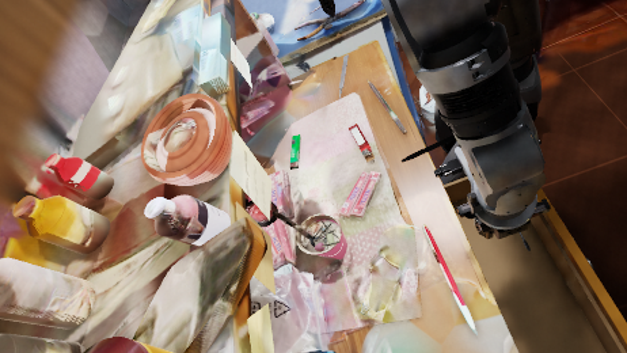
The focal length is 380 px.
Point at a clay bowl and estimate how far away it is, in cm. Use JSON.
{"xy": [200, 132], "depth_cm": 35.2}
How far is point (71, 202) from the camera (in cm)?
35.7
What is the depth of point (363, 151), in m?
0.67
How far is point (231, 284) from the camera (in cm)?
28.3
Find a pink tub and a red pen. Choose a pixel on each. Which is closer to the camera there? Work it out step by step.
Pink tub: pixel (308, 232), depth ~ 59.6 cm
Red pen: pixel (463, 310), depth ~ 48.9 cm
Compare the depths: 48.9 < 59.6
Answer: red pen
